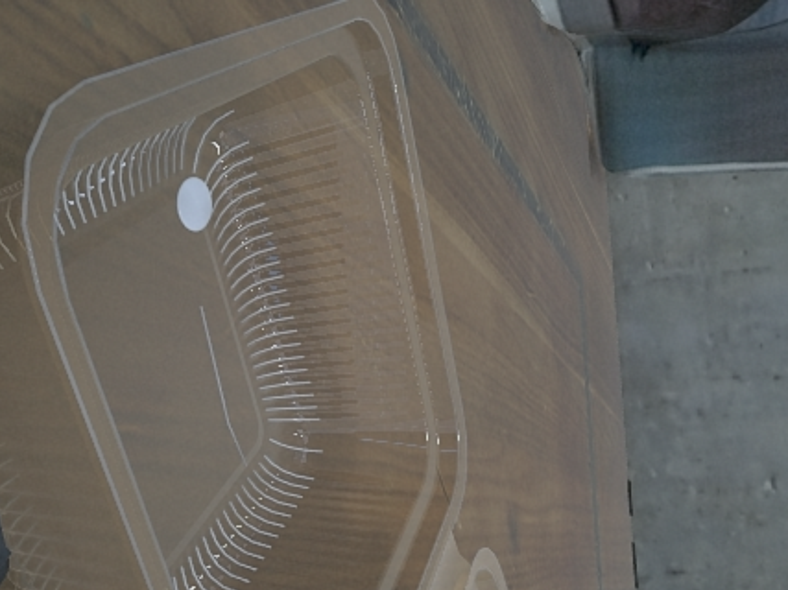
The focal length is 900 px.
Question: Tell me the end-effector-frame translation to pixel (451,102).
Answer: left 0.3 in / down 1.1 in / forward 14.8 in

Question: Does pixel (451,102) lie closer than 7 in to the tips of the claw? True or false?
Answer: false

